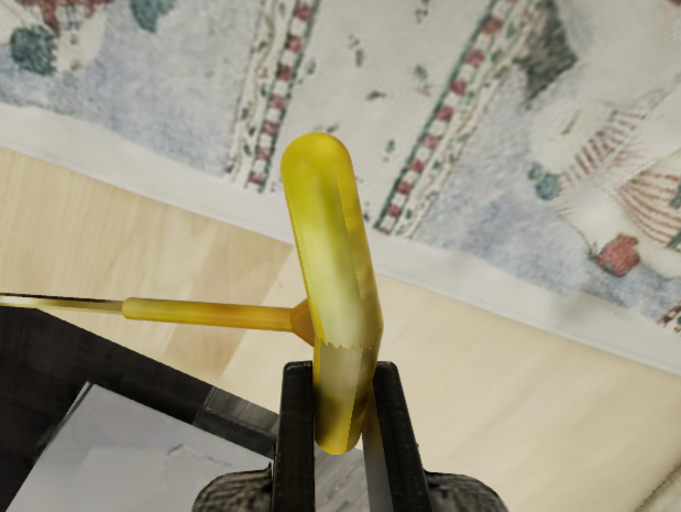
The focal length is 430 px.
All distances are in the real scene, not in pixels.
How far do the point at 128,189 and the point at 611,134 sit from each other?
0.790ft

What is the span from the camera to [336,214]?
0.066 m

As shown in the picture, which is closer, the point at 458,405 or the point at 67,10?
the point at 67,10

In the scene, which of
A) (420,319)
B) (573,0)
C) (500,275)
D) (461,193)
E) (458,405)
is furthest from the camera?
(458,405)

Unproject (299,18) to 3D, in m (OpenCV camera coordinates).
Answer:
(-0.018, -0.103, 0.189)

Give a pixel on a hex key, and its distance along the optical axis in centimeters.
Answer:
(325,233), 6.7 centimeters

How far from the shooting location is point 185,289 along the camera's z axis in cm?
26.6

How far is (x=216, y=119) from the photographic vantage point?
0.211 metres

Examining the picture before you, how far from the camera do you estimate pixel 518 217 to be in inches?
8.97

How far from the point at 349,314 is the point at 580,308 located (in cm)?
22.2

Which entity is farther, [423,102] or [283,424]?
[423,102]

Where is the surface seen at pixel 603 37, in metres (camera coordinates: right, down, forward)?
(0.107, -0.089, 0.187)

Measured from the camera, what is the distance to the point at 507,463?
325 mm

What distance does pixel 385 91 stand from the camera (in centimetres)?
20.1

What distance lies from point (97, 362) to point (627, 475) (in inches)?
64.10

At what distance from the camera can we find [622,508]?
1.120 feet

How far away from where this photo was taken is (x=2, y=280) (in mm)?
272

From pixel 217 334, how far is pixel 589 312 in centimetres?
22.4
